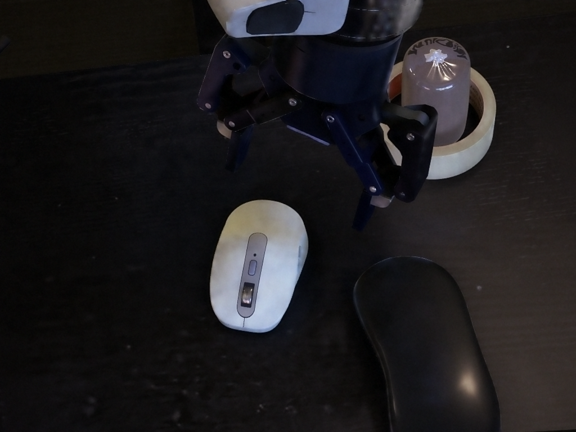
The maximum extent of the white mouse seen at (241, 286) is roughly 3.9in.
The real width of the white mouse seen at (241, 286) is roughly 2.4in.
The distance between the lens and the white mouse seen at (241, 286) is 42.6in.
